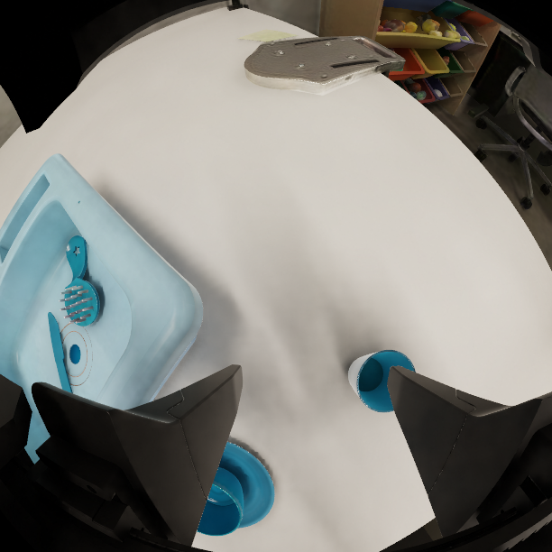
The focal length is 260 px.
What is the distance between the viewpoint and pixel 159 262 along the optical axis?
0.127m

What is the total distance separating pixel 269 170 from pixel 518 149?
1.660 m

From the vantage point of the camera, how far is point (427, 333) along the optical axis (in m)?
0.195

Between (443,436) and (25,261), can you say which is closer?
(443,436)

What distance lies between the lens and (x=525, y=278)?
197 millimetres

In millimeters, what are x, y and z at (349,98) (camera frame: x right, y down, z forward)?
(96, -249, 286)

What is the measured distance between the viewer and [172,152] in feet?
0.907

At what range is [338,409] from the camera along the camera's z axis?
18.4cm

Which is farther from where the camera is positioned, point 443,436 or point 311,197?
point 311,197

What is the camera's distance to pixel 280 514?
0.158 meters

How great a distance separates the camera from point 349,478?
0.164 metres

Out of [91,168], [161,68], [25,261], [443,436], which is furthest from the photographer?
[161,68]

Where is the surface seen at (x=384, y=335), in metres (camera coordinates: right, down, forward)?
(0.092, 0.050, 0.198)

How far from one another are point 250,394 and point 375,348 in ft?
0.366

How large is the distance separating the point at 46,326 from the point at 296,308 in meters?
0.256

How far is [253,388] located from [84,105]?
657mm

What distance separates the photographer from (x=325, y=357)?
198 mm
